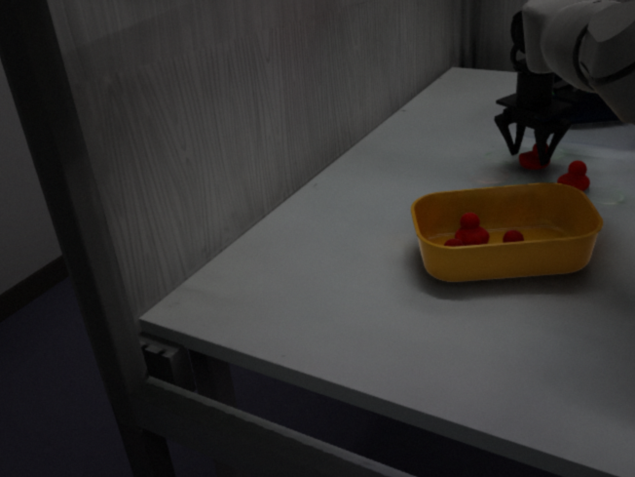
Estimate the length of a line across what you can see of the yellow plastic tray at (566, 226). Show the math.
Actual size ≈ 24.4 cm
Edge pixels: (417, 238), (602, 224)
Size in the image = √((602 - 417)² + (238 - 224)²) = 186 px
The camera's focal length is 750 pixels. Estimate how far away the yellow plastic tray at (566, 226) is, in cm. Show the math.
Distance from the camera = focal length × actual size / size in the image = 750 × 24.4 / 186 = 98.4 cm
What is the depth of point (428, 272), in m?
1.036
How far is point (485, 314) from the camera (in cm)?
94.1
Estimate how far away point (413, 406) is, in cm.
81.6
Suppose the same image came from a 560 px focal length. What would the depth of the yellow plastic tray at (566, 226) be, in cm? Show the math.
Distance from the camera = focal length × actual size / size in the image = 560 × 24.4 / 186 = 73.5 cm
